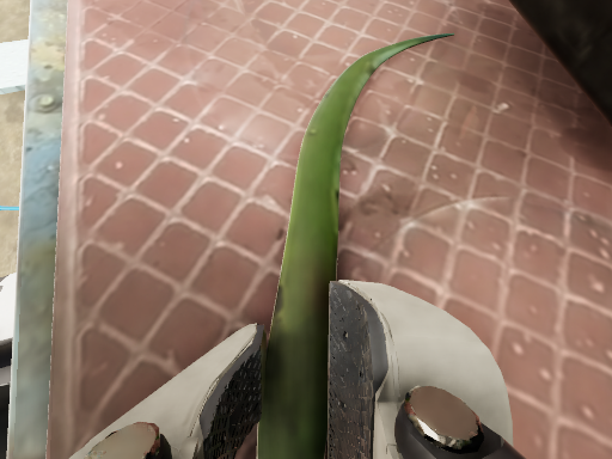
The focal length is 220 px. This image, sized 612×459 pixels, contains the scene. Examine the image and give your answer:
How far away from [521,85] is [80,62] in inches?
10.23

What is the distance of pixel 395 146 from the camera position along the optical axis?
0.116 m

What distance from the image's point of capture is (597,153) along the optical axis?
0.400 feet

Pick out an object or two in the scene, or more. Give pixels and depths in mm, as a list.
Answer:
- green leaf (288,349): 74 mm

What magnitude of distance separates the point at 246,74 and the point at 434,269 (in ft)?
0.465

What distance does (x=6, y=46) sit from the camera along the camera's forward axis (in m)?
1.049

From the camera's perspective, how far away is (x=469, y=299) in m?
0.090

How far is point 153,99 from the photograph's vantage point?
118 mm

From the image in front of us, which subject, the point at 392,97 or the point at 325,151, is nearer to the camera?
the point at 325,151

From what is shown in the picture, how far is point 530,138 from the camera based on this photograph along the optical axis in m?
0.123

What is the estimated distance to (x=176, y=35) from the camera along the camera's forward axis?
137 mm

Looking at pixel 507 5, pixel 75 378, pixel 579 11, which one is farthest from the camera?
pixel 507 5

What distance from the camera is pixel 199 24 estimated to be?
14.2 cm

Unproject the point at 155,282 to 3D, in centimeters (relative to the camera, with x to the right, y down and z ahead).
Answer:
(-5.8, 2.0, 8.5)

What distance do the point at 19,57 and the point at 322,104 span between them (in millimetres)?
1765

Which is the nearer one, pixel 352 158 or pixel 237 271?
pixel 237 271

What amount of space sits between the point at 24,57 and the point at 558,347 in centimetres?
188.3

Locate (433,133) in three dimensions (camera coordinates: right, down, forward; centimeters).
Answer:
(6.9, -5.2, 12.0)
